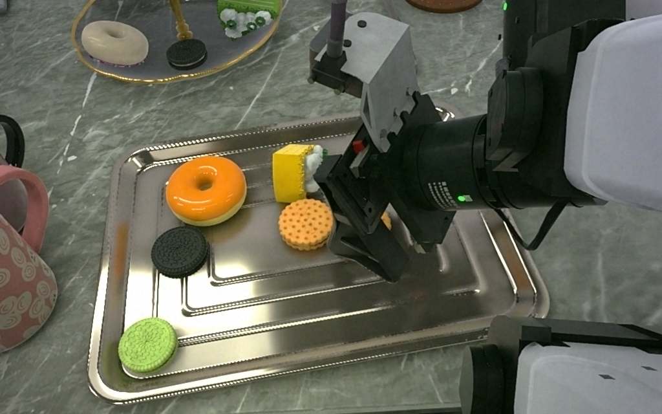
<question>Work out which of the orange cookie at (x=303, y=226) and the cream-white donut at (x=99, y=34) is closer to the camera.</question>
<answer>The orange cookie</answer>
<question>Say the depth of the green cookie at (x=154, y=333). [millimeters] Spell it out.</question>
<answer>Three hundred seventy-four millimetres</answer>
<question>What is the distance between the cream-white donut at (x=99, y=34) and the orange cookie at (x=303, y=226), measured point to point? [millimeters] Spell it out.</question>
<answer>Three hundred thirty-two millimetres</answer>
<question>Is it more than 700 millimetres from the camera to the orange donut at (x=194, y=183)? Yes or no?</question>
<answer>No</answer>
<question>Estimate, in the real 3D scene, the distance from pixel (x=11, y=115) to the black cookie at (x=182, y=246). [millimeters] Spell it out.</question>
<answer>Two hundred ninety-three millimetres</answer>
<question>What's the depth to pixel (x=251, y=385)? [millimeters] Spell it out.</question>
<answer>Three hundred sixty-two millimetres</answer>
